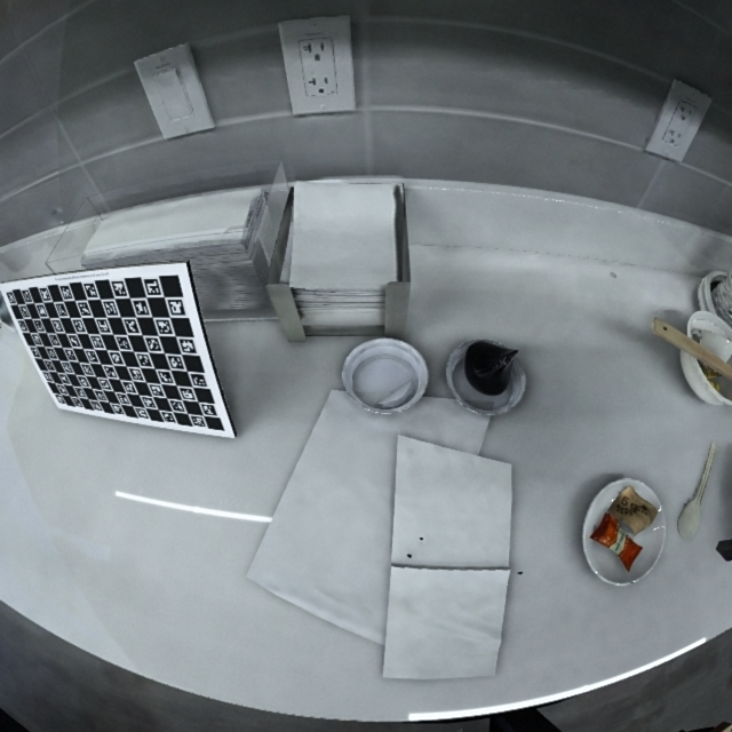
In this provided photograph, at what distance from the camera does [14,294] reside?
0.949 feet

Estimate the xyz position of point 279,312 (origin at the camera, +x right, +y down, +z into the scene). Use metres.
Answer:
(-0.093, -0.057, 0.385)

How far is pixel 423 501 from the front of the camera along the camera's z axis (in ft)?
1.13

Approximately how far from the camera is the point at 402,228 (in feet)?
1.27

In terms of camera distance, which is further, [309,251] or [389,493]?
[309,251]

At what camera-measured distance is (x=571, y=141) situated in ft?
1.13

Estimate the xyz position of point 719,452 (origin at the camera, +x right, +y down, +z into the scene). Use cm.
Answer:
(50.6, 12.3, 34.2)

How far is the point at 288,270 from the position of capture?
375 millimetres

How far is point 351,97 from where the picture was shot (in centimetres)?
32.3

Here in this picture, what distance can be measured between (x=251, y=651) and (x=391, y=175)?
0.57 meters

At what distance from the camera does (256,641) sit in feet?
0.94

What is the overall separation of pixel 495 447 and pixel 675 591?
1.034ft

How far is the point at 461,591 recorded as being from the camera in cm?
30.3

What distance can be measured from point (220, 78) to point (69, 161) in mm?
274

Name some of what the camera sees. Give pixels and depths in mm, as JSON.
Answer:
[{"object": "red sauce packet", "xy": [612, 541], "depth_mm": 299}, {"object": "shallow white container", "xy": [406, 370], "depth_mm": 417}, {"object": "paper napkin", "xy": [347, 555], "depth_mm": 328}, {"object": "side plate", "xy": [601, 564], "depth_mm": 297}, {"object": "white paper", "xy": [443, 532], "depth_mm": 331}, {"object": "napkins", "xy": [329, 224], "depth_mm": 396}]

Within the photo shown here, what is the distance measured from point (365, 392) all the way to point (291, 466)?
0.371ft

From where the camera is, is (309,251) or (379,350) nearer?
(309,251)

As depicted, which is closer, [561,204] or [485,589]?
[485,589]
